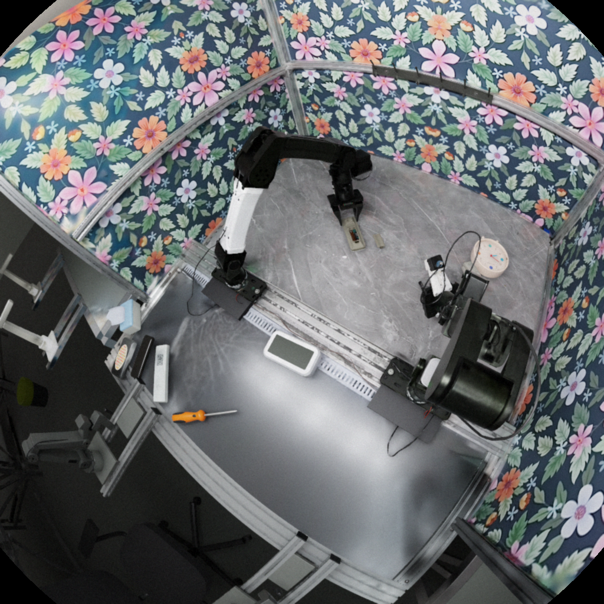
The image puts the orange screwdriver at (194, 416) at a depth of 64 centimeters.
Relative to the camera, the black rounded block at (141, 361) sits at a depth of 77 centimeters.
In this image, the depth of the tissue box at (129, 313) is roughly 81 centimeters.
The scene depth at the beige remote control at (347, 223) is 82 centimeters.
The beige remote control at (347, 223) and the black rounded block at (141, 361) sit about 81 centimeters from each other.
